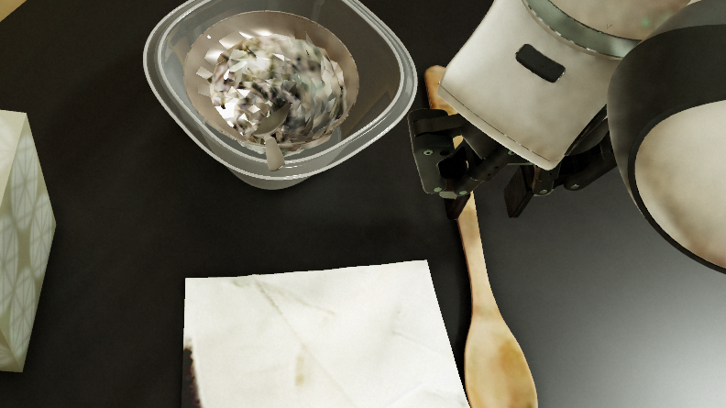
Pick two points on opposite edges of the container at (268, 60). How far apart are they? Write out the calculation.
Actual size ≈ 11.9 cm
Edges: (199, 35), (342, 122)
Apparent size = √((342 − 199)² + (122 − 35)²) = 167 px
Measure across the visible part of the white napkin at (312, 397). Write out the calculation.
Actual size ≈ 17.4 cm
Edges: (181, 407), (462, 386)
Apparent size = √((462 − 181)² + (407 − 386)²) = 282 px
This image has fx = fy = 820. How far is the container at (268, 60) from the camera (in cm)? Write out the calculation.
Distance = focal length × actual size ÷ apparent size = 820 × 11.9 ÷ 167 = 58.4 cm
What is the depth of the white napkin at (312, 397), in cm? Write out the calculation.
Distance = focal length × actual size ÷ apparent size = 820 × 17.4 ÷ 282 = 50.6 cm
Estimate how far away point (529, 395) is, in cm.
51.2
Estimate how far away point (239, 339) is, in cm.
52.3
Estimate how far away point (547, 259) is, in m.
0.578
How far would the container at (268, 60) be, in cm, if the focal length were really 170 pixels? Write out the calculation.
Distance = focal length × actual size ÷ apparent size = 170 × 11.9 ÷ 167 = 12.1 cm
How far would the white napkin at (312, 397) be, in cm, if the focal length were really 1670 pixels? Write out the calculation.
Distance = focal length × actual size ÷ apparent size = 1670 × 17.4 ÷ 282 = 103.0 cm
